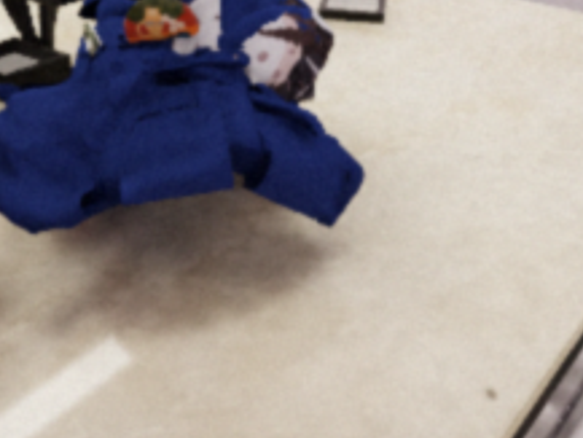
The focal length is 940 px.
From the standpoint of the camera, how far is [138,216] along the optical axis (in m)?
0.625

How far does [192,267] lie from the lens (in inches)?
22.62

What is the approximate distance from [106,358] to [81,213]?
76mm

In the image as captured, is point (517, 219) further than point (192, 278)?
Yes

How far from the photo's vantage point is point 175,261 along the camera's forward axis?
0.579 m

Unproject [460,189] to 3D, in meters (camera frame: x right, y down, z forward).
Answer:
(0.122, -0.021, 0.663)

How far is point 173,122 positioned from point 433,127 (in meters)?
0.300

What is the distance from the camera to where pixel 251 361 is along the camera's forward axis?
0.500 metres

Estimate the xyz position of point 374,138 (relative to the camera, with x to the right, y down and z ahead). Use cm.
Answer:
(6.6, -6.4, 73.2)

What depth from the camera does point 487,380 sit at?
19.19 inches

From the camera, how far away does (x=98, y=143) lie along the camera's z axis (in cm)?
51.9

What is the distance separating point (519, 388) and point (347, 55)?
0.479 meters

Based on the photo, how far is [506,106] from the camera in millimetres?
793

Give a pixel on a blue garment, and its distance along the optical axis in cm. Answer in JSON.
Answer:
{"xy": [170, 114], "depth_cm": 51.6}

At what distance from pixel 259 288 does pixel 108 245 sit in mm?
104

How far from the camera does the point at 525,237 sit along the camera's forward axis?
608 mm
